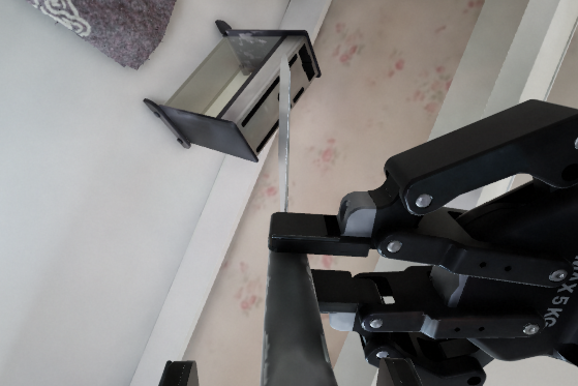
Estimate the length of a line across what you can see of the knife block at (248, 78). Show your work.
Physical size ≈ 28.1 cm
Edge pixels: (185, 147), (293, 30)
Apparent size = √((293 − 185)² + (147 − 30)²) = 159 px
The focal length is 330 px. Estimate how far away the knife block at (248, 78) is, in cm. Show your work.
Distance from the camera = focal length × physical size ÷ apparent size = 330 × 28.1 ÷ 159 = 58.3 cm
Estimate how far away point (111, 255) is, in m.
0.62
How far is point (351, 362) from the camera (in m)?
0.52
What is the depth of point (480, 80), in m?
0.51
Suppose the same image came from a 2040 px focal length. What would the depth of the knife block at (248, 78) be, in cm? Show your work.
Distance from the camera = focal length × physical size ÷ apparent size = 2040 × 28.1 ÷ 159 = 360.5 cm
